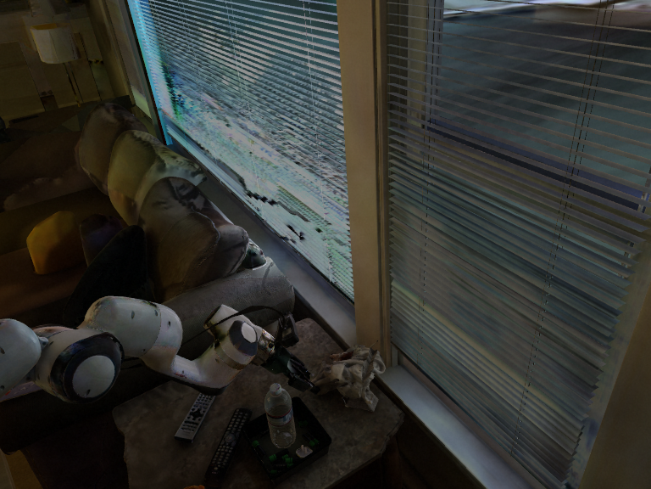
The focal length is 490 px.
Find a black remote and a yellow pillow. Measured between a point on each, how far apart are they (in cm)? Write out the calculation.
Black remote: pixel (228, 446), depth ≈ 121.1 cm
Yellow pillow: pixel (46, 250), depth ≈ 205.2 cm
Offset across the image ≈ 104.6 cm
Depth offset = 205.2 - 121.1 = 84.1 cm
Straight-line distance = √(offset across the image² + depth offset²) = √(104.6² + 84.1²) = 134.2 cm
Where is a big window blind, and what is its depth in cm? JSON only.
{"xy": [301, 205], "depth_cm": 168.5}
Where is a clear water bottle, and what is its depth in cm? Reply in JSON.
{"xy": [285, 418], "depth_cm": 115.7}
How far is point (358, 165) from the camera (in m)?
1.199
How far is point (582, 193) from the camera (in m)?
0.718
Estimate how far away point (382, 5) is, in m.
0.944
